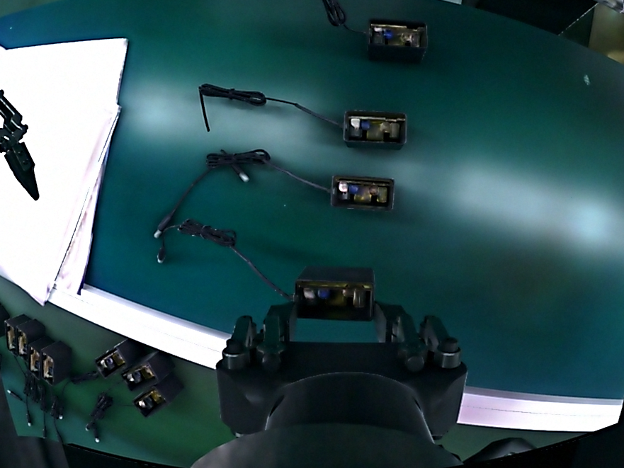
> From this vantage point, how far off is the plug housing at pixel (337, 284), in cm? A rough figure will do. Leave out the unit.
23
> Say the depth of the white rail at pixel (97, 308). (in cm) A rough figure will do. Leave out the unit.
36
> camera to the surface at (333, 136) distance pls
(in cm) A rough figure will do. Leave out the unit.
32
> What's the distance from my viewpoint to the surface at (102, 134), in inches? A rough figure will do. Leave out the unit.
14
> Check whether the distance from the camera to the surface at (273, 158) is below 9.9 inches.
No.
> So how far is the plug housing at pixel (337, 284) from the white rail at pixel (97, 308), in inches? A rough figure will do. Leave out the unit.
12
